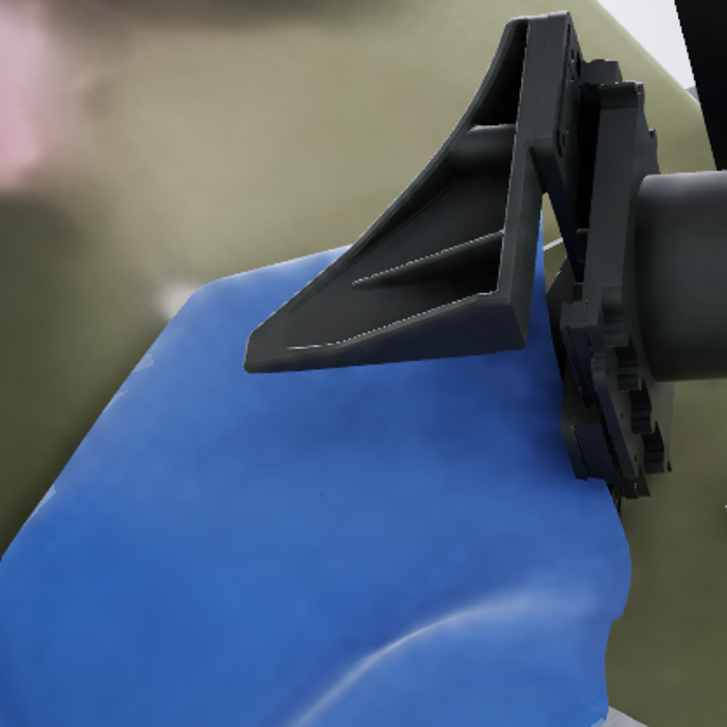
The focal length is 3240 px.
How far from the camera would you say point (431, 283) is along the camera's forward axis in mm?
859

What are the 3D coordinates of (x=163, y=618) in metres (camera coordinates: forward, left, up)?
(0.867, 0.054, -0.068)

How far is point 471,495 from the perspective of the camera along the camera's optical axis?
0.880 m

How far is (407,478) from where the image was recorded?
883 mm

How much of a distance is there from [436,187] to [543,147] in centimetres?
3.5

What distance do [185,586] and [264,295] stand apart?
116mm

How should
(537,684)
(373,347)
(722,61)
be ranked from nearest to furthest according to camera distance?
(537,684) < (373,347) < (722,61)

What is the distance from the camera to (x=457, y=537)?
873 millimetres

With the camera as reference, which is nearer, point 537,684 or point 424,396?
point 537,684

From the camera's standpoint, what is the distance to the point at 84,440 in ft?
3.049

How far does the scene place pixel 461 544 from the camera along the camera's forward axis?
87.1cm

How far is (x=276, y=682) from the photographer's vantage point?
0.854m

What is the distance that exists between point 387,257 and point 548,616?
0.365ft

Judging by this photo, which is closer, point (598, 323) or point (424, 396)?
point (598, 323)

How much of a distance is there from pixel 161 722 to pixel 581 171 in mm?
191

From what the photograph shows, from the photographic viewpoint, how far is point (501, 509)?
2.879 feet

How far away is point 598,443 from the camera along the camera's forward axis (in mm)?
875

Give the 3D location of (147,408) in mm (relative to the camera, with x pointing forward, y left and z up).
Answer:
(918, 61, -13)

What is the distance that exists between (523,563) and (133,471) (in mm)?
113

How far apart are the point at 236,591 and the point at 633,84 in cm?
17.4

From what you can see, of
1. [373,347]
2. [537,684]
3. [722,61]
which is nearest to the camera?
[537,684]

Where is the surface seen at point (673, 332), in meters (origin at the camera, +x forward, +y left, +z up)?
(0.868, -0.083, 0.008)

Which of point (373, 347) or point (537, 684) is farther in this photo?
point (373, 347)
